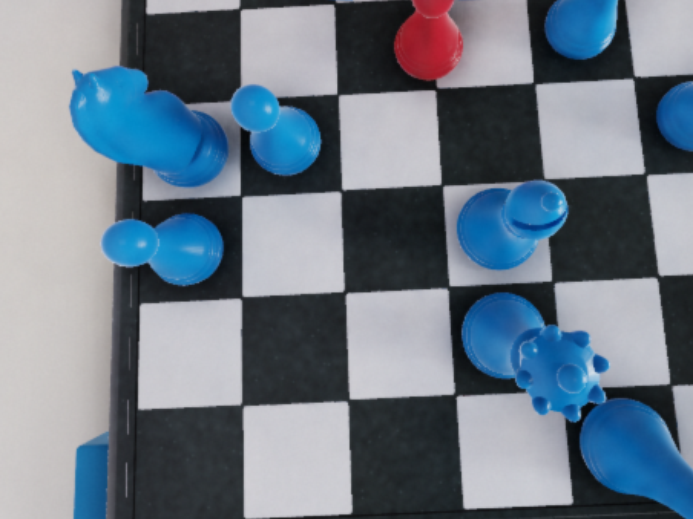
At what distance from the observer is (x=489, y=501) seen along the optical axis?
0.08m

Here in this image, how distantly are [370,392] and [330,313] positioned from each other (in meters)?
0.02

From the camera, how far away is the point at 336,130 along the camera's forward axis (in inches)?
3.41

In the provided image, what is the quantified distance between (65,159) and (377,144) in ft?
0.28

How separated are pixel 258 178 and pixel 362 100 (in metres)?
0.03

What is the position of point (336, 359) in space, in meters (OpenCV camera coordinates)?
(-0.001, 0.020, 0.085)

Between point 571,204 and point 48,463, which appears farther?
point 48,463

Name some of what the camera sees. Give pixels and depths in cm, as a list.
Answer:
- red pawn [420, 57]: 7.8 cm
- blue knight [132, 121]: 7.0 cm

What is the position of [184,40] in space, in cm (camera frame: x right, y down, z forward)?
(-3.5, -5.0, 9.3)

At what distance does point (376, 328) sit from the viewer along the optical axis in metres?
0.08

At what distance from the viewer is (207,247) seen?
0.09 meters

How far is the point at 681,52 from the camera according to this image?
0.243 ft

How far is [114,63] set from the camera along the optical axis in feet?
0.38

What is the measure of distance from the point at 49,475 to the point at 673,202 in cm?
15.7

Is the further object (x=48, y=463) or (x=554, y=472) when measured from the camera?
(x=48, y=463)

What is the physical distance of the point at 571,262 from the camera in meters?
0.08

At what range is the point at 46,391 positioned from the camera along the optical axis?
0.11m
